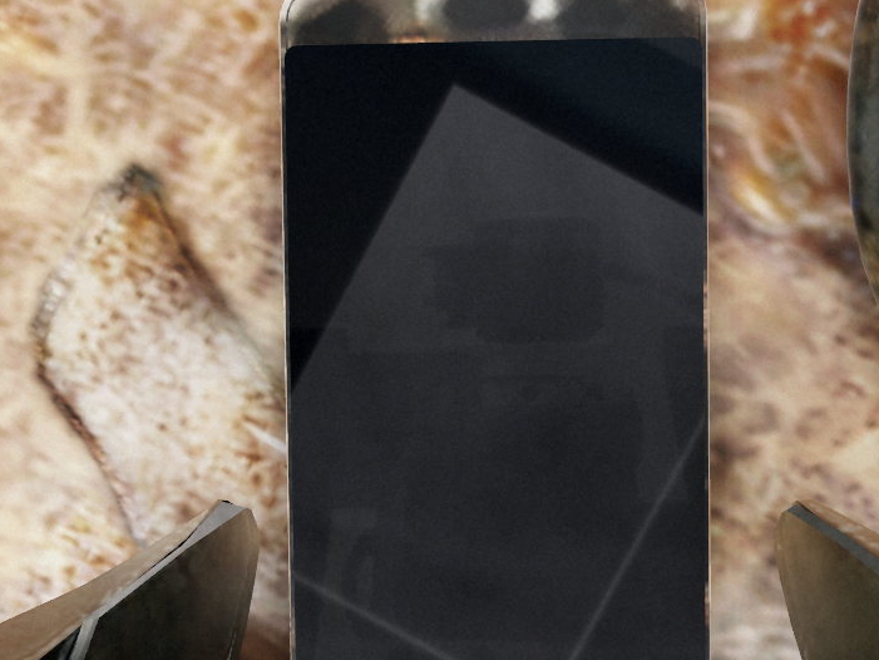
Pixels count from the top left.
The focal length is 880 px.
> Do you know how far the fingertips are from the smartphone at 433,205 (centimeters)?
about 4.9 cm
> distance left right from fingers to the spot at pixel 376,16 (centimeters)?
left 2.2 cm
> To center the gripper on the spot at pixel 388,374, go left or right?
left
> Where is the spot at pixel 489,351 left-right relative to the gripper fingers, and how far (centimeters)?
left 0.3 cm
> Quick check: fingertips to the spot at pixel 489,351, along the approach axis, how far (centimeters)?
about 2.0 cm
